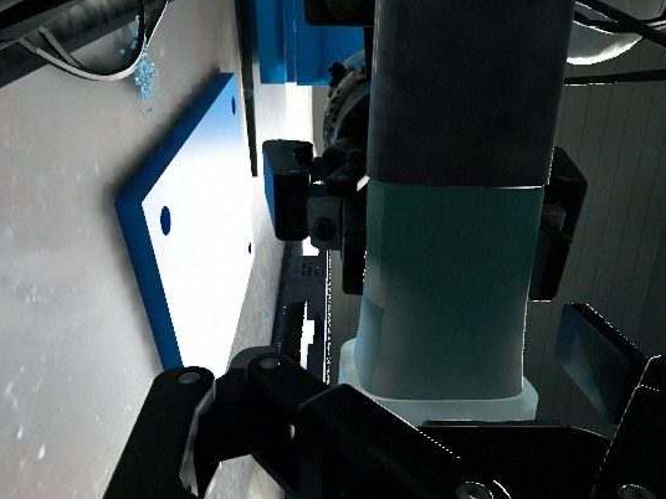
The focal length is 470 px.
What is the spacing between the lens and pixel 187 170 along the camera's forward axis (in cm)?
53.1

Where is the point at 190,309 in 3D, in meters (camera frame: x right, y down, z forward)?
(-0.166, 0.071, 0.545)

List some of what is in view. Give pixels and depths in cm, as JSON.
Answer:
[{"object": "black power cord", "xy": [66, 61], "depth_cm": 33.1}, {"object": "blue panel", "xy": [195, 176], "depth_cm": 56.4}]

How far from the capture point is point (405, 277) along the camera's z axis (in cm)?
13.3

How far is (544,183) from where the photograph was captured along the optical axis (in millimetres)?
130

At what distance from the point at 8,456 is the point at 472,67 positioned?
0.321 metres

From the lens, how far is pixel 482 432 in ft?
0.308

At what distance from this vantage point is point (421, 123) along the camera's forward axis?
12.1cm

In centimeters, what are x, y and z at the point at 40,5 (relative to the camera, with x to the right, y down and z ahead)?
(-5.2, -4.3, 8.5)

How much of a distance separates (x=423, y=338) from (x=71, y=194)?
12.02 inches

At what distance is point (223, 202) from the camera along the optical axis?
0.704 meters

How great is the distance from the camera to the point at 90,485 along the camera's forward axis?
36.4cm

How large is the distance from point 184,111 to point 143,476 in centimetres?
58.5

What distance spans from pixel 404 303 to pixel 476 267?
0.074 ft

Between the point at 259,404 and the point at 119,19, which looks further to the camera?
the point at 119,19

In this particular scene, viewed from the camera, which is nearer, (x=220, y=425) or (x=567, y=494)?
(x=567, y=494)

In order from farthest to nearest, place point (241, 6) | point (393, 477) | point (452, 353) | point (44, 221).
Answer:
1. point (241, 6)
2. point (44, 221)
3. point (452, 353)
4. point (393, 477)

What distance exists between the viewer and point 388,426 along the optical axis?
0.280ft
